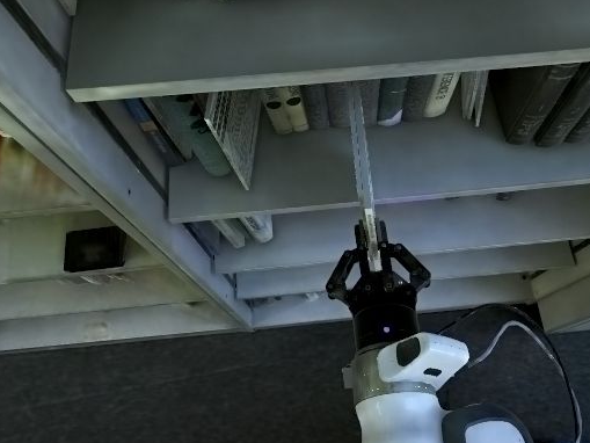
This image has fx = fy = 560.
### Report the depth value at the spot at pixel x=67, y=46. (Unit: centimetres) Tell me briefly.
I'd estimate 56.2 cm.

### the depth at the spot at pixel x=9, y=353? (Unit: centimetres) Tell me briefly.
That's 205.2 cm.

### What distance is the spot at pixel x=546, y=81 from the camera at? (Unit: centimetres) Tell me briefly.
Estimated at 72.3 cm.

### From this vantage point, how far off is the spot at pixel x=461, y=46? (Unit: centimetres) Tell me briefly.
Looks like 53.1 cm.

